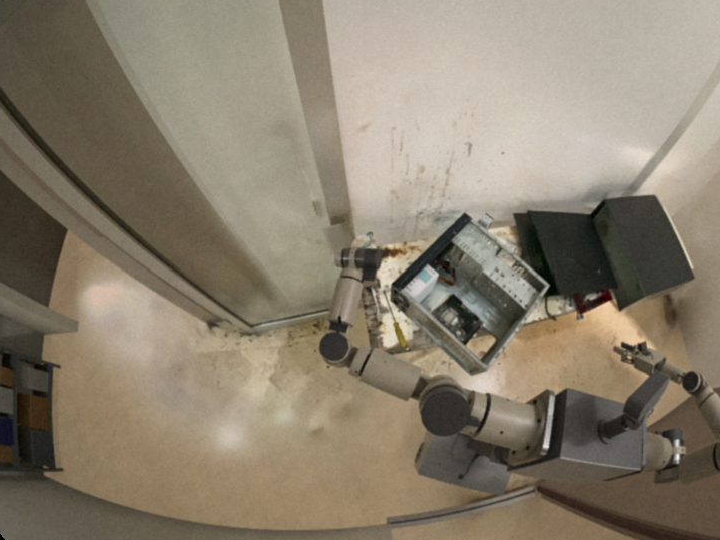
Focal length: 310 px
In this image, the depth of the grey metal computer case @ [514, 291] is roughly 99.5 cm.
The camera sees the spot at pixel [662, 445] at a depth of 48.7 cm.
When the black computer case side panel @ [563, 230] and the spot at pixel [537, 412] are compared by distance to the camera, the closer is the spot at pixel [537, 412].
A string stretched from the grey metal computer case @ [514, 291] to the black computer case side panel @ [563, 230] would measure 43.6 cm.
The vector from the spot at pixel [662, 445] to the spot at pixel [468, 259] has a length of 99.0 cm.
From where the picture was taken, the spot at pixel [527, 217] is about 124.2 cm away.
